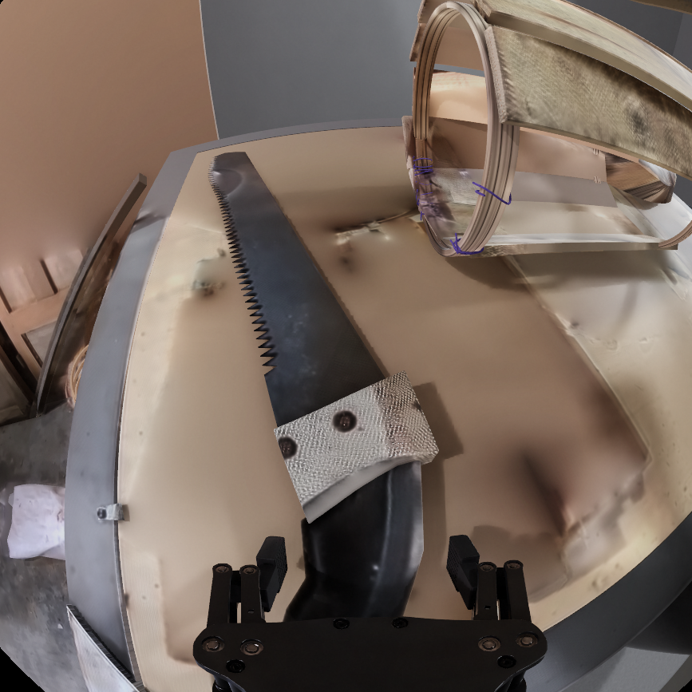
[request] farther from camera: the surface at x=23, y=413 than the surface at x=321, y=417?
[reply] yes
[request] Find the distance between the pruning saw @ x=354, y=444 and the camera.
[reply] Its depth is about 5.7 in.
[request] How far back from the lens is the surface at x=529, y=76?
[reply] Maybe 3.7 in.
[request] Looking at this photo, what's the depth of the surface at x=542, y=57?
[reply] About 3.5 in.
[request] At what distance from the camera does the surface at x=618, y=180 appear?
[reply] Approximately 13.6 in.
[request] i need the depth for the surface at x=577, y=31
[reply] That's 3.3 in.
[request] Guess how far the surface at x=195, y=21 is from the lens.
[reply] 14.6 in or so.
